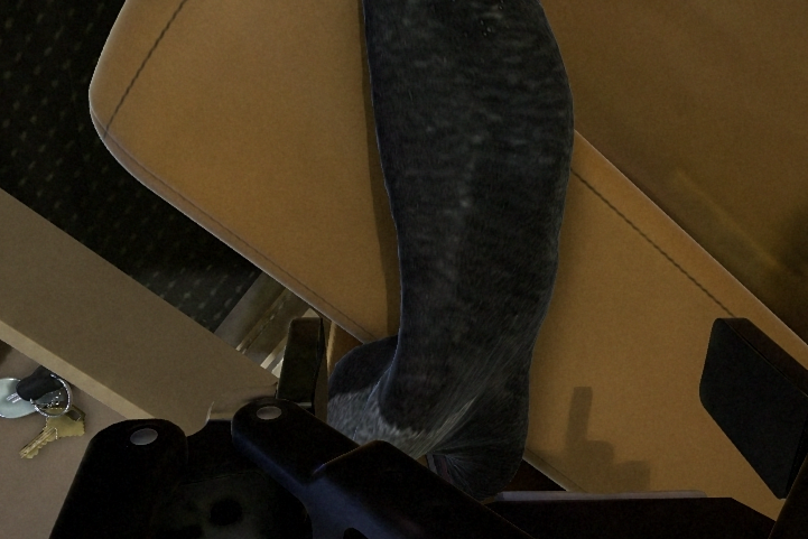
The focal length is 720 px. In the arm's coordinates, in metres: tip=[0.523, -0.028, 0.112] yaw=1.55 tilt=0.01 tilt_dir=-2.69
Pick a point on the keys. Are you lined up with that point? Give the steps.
Keys: at (31, 398)
Going straight down, the gripper lands at: (489, 286)
Offset right in the picture ~ -0.232 m
Offset up in the picture ~ -0.142 m
Picture right, in the arm's axes = (cos(yaw), sin(yaw)) = (cos(1.55), sin(1.55)) = (0.021, 1.000)
Picture up, in the arm's axes = (-sin(yaw), cos(yaw)) = (-1.000, 0.021)
Move = offset right * picture right + offset up * picture up = -0.232 * (0.021, 1.000) + (-0.142) * (-1.000, 0.021) = (0.137, -0.235) m
Target = tip + move = (0.523, -0.028) + (0.137, -0.235) = (0.660, -0.263) m
Length of the move = sqrt(0.137**2 + (-0.235)**2) = 0.272 m
Lined up (within 0.02 m)? 0.272 >= 0.02, so no
